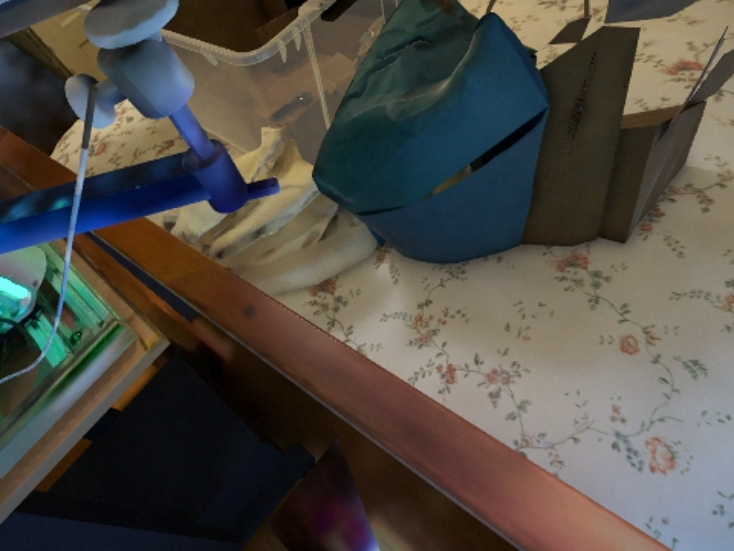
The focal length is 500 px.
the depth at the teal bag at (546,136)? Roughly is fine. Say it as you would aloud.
fifty centimetres
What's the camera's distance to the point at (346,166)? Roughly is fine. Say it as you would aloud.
fifty-four centimetres
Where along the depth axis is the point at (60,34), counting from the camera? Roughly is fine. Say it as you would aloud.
two hundred nine centimetres
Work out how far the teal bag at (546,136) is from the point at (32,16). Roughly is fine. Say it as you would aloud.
forty-five centimetres
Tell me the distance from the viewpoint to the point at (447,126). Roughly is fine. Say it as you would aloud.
forty-six centimetres
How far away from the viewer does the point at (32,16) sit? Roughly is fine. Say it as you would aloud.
seventeen centimetres
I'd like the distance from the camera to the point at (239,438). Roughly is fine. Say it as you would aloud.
one hundred twenty-one centimetres
